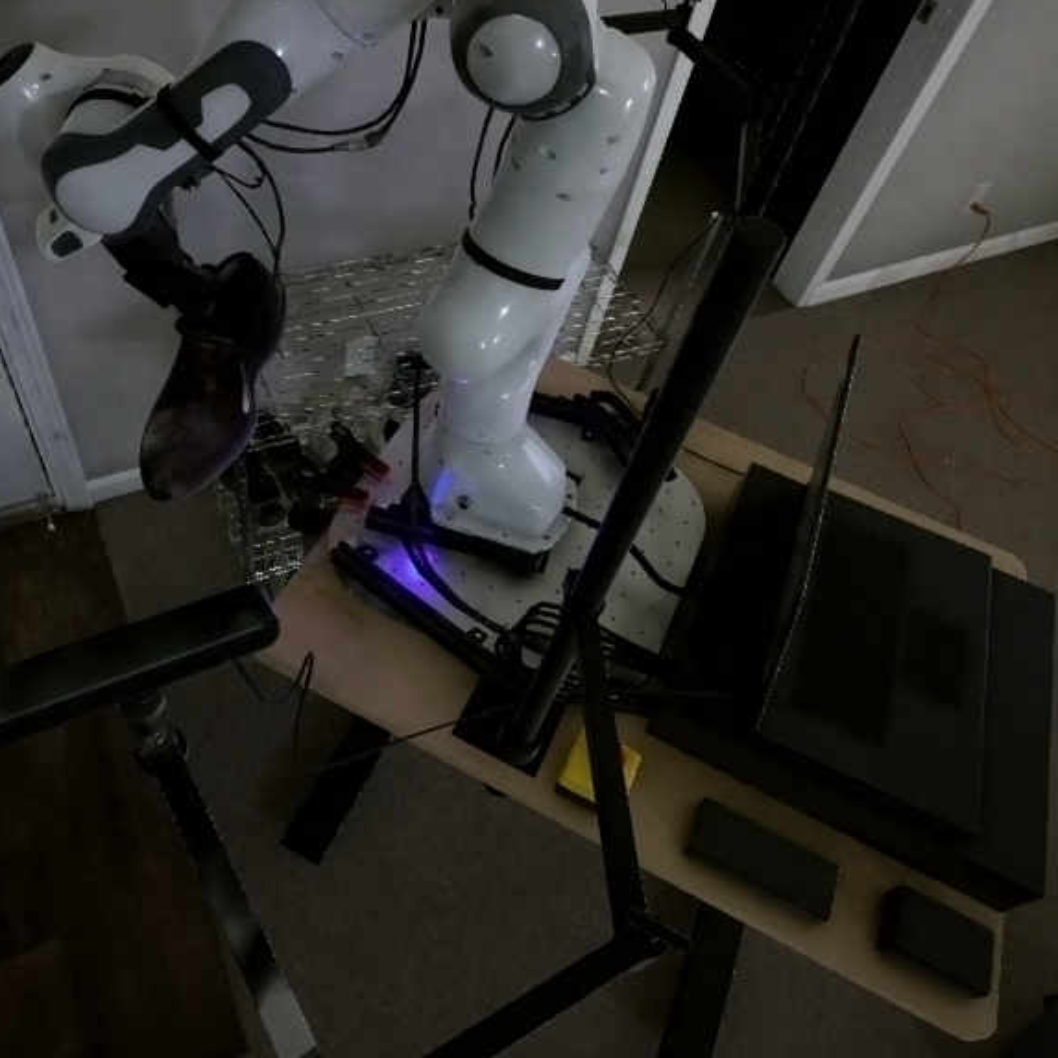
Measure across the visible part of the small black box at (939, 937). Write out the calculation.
True span ≈ 7.8 cm
Opposite edges: (921, 976), (954, 909)
Apparent span = √((954 - 921)² + (976 - 909)²) = 75 px
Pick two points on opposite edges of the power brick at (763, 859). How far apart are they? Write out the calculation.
True span ≈ 7.0 cm
Opposite edges: (748, 889), (778, 833)
Apparent span = √((778 - 748)² + (889 - 833)²) = 64 px
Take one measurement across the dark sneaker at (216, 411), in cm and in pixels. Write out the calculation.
True span ≈ 29.1 cm
Opposite edges: (193, 494), (261, 258)
Apparent span = √((261 - 193)² + (494 - 258)²) = 246 px
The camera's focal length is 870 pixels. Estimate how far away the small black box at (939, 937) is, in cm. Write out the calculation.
Depth = focal length · true span / apparent span = 870 · 7.8 / 75 = 90.5 cm
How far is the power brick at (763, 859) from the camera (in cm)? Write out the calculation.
Depth = focal length · true span / apparent span = 870 · 7.0 / 64 = 95.2 cm
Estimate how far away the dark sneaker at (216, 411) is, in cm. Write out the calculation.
Depth = focal length · true span / apparent span = 870 · 29.1 / 246 = 102.9 cm
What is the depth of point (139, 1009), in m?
1.455
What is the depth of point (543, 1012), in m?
0.534
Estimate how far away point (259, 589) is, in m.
0.547
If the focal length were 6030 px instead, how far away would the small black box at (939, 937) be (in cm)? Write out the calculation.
Depth = focal length · true span / apparent span = 6030 · 7.8 / 75 = 627.1 cm
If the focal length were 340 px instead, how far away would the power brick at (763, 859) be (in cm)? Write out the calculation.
Depth = focal length · true span / apparent span = 340 · 7.0 / 64 = 37.2 cm
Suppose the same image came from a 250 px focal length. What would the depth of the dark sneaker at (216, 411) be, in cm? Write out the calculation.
Depth = focal length · true span / apparent span = 250 · 29.1 / 246 = 29.6 cm
